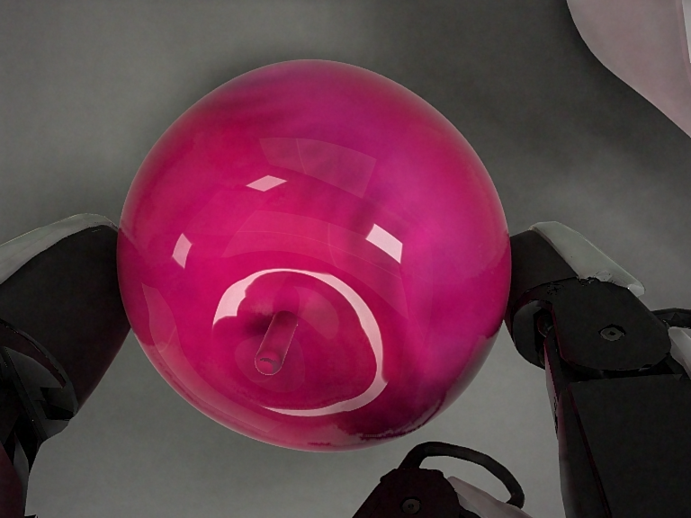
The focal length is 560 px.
Q1. What distance is point column 38, row 144 from the camera at?
(A) 12 inches
(B) 3 inches
(C) 6 inches
A1. C

Q2. Please tell me the depth of point column 434, row 45 as seen from the camera.
(A) 5 inches
(B) 9 inches
A2. A

Q3. Now find how far point column 503, row 272 is from point column 256, row 124.
(A) 1 inch
(B) 2 inches
A3. B

Q4. How far does the pink apple at column 294, row 324 lie from the point of view of this shot?
(A) 4 inches
(B) 6 inches
(C) 2 inches
A4. A

